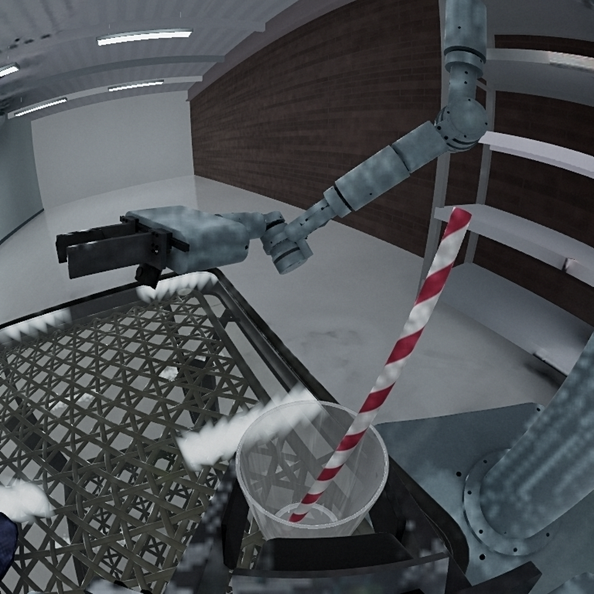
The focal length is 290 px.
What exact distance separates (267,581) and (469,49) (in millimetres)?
568

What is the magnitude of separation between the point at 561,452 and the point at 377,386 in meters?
0.39

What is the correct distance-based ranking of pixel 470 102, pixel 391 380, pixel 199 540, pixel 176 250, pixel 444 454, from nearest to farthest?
pixel 199 540, pixel 391 380, pixel 176 250, pixel 470 102, pixel 444 454

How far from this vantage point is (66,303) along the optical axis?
45.4cm

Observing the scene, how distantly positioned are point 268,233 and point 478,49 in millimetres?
461

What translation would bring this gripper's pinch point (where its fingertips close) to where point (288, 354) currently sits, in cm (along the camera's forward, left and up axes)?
(22.3, 1.6, 2.0)

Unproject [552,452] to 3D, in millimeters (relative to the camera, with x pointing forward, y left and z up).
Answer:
(253, -347, -212)

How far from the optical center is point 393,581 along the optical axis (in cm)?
2.3

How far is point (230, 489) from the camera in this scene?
96 mm

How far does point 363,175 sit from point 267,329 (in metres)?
0.24

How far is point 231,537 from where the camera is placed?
0.259 feet

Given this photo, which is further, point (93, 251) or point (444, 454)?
point (444, 454)

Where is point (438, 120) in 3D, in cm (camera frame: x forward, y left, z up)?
(35.9, -21.7, 27.1)

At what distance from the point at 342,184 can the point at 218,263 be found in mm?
206

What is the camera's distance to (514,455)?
341mm

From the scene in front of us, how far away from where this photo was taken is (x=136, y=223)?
0.987ft

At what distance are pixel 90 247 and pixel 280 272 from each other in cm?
28.5

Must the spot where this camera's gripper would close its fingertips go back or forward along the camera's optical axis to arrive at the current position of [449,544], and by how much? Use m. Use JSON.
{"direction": "forward", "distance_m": 0.027}

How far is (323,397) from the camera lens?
29.2cm

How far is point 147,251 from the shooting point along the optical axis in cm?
26.9

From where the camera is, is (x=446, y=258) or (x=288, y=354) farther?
(x=288, y=354)

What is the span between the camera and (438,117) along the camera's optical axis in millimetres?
364

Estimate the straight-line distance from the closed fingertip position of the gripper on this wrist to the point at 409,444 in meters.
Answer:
0.52

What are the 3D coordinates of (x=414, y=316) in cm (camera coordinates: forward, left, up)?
(9.2, -3.9, -0.6)

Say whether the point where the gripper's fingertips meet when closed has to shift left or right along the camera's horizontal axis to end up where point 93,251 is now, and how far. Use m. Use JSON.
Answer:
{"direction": "left", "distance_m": 0.190}

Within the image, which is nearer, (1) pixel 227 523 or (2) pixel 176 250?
(1) pixel 227 523

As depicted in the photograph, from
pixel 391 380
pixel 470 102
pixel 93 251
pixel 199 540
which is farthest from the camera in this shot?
pixel 470 102
